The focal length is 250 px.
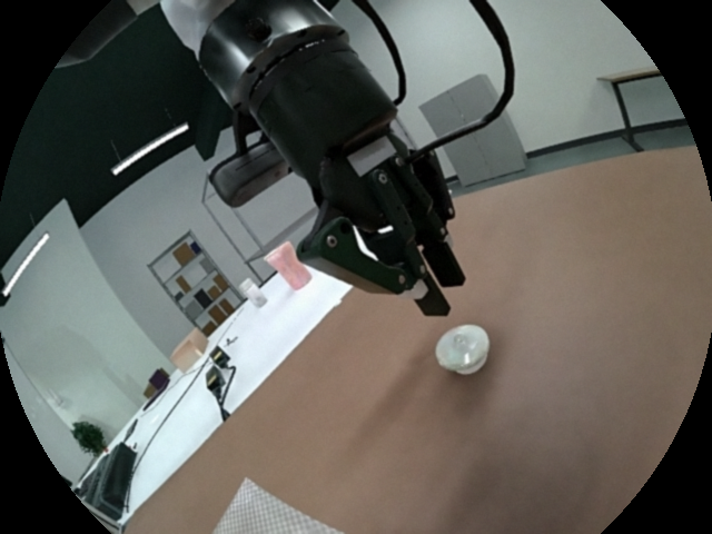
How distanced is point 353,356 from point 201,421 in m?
0.391

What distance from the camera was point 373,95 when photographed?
105mm

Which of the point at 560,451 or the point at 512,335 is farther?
the point at 512,335

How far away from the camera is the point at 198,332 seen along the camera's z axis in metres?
0.854

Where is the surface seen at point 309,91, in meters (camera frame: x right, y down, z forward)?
(-0.022, -0.083, 0.097)

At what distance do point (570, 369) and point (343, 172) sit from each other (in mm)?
225

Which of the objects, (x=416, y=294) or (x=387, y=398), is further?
(x=387, y=398)

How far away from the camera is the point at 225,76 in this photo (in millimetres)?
93

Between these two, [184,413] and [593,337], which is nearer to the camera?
[593,337]

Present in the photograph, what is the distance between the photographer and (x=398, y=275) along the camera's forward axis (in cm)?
13.5

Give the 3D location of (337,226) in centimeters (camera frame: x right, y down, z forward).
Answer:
(-0.8, -1.9, 11.3)

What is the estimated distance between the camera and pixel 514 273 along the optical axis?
0.898 ft

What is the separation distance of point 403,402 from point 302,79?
27.0cm

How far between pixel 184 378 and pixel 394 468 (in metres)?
0.875

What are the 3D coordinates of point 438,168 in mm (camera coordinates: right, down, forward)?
(63, -75, 173)

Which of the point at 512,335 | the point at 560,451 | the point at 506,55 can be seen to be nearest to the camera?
the point at 506,55

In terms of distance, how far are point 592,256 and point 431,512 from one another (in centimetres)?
30.6

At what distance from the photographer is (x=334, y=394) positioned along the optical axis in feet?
0.939

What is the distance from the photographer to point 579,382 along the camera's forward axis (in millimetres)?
124

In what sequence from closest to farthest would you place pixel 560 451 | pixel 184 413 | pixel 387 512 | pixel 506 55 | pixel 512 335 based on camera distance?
pixel 506 55 < pixel 560 451 < pixel 387 512 < pixel 512 335 < pixel 184 413

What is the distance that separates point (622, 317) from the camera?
0.417ft

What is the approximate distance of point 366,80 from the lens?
10.3 cm

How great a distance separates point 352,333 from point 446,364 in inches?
8.17
